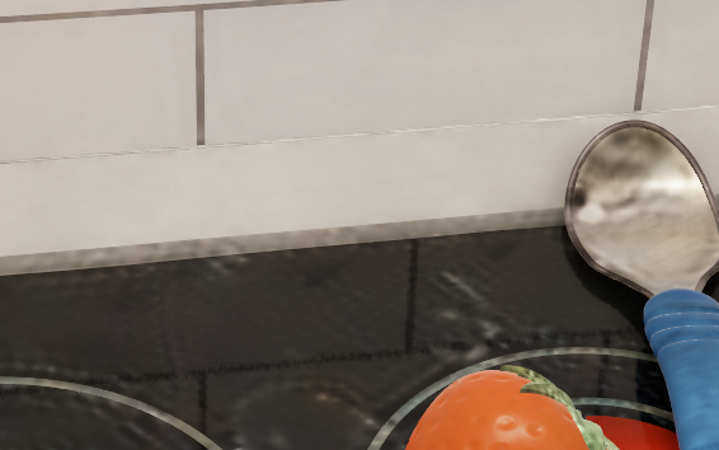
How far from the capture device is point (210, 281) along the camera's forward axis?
19.58 inches

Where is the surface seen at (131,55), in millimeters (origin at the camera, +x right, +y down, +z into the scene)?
(-47, -35, 522)

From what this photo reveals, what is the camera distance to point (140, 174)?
1.743ft

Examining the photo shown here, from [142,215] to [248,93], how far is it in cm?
3.6

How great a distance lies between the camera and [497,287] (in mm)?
499

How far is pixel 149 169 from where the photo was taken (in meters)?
0.533

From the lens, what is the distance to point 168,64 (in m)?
0.525

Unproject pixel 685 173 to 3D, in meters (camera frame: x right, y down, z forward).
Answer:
(0.069, -0.011, 0.522)

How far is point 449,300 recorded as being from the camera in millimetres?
495

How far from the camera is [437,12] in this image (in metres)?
0.530

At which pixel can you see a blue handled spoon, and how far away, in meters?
(642, 219), 0.516 meters

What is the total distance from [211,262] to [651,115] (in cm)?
11.4

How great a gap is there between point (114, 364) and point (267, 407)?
3.1cm

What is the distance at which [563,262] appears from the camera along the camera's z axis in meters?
0.506
